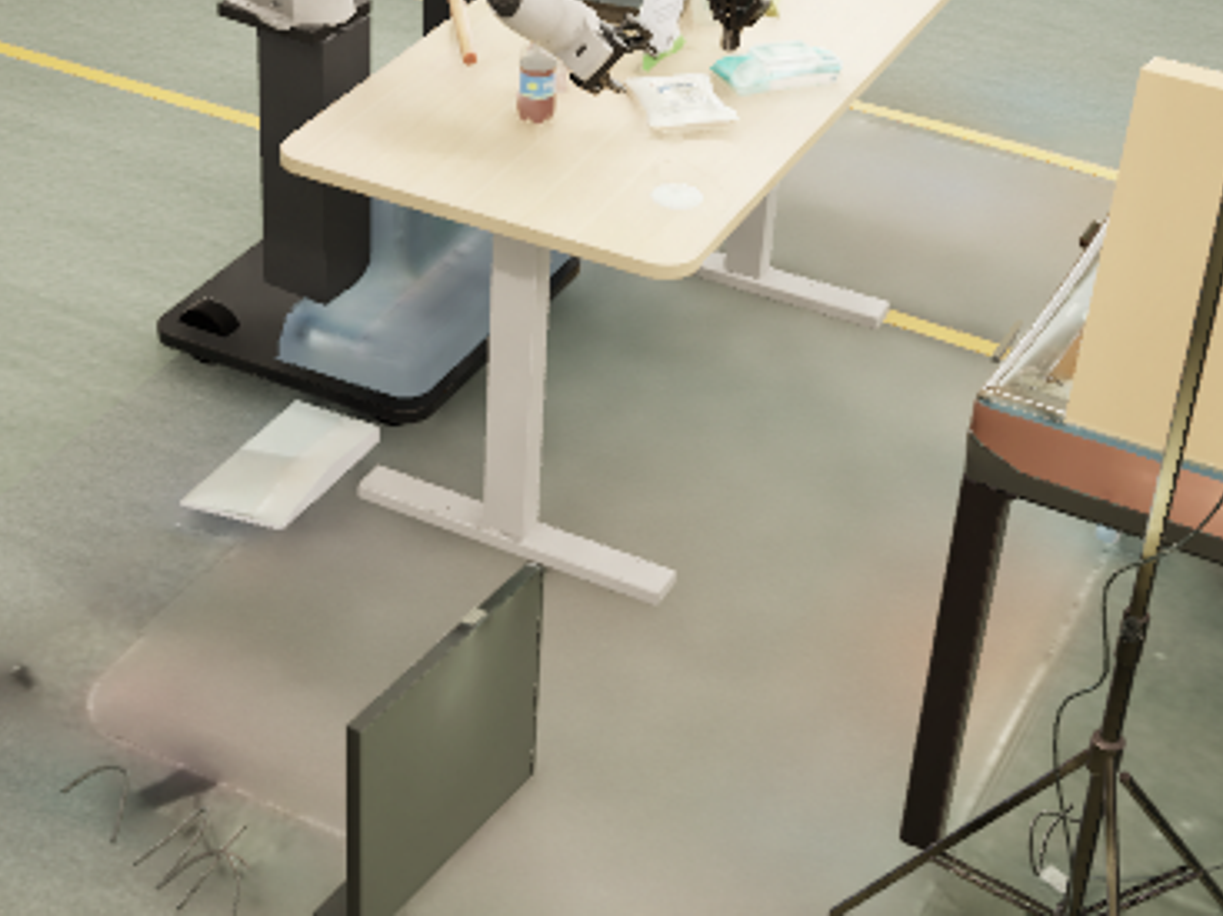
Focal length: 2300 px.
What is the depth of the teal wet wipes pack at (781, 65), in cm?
371.3
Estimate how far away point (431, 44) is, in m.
3.84
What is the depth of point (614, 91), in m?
3.58
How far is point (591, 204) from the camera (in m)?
3.39
